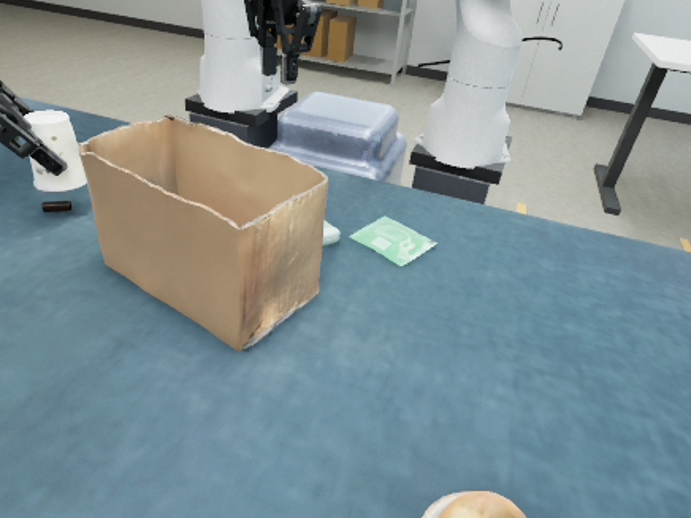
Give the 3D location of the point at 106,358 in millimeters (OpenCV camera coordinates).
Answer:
(-236, 99, 489)

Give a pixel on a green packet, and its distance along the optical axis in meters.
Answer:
(397, 236), 0.714 meters

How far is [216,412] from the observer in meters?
0.45

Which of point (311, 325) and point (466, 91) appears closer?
point (311, 325)

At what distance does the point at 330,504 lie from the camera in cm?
39.0

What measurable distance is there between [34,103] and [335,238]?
76.4 centimetres

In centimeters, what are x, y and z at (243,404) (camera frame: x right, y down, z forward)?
(-9.5, 13.6, 46.0)

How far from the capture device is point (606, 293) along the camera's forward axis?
66.5cm

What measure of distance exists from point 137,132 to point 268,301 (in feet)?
0.84

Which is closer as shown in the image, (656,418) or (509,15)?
(656,418)

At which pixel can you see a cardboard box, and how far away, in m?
(222,198), 0.617 m

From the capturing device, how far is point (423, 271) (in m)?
0.67

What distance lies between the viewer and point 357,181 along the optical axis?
0.87m

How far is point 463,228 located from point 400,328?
0.873 feet

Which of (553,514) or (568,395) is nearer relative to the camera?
(553,514)

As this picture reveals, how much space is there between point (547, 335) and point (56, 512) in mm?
512

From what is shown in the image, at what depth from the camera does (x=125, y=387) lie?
46.3 centimetres

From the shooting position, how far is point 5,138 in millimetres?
560

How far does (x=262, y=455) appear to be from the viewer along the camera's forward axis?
1.375ft

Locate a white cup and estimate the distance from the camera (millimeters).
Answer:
[51,124], 610 millimeters
